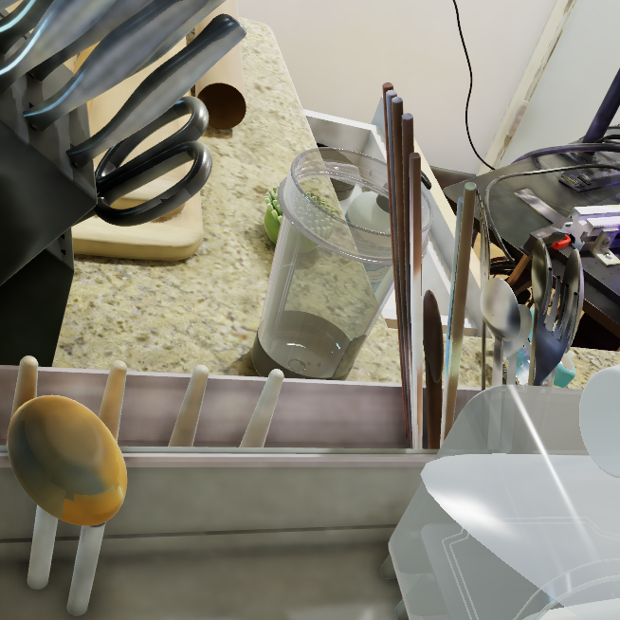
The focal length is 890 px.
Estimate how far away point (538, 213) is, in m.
1.302
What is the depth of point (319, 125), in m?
1.157
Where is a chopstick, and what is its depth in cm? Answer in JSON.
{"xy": [417, 345], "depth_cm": 47.4}
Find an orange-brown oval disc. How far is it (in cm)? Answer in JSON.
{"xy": [63, 429], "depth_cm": 41.2}
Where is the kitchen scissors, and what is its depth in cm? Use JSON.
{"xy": [109, 173], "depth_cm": 52.0}
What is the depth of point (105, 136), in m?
0.461
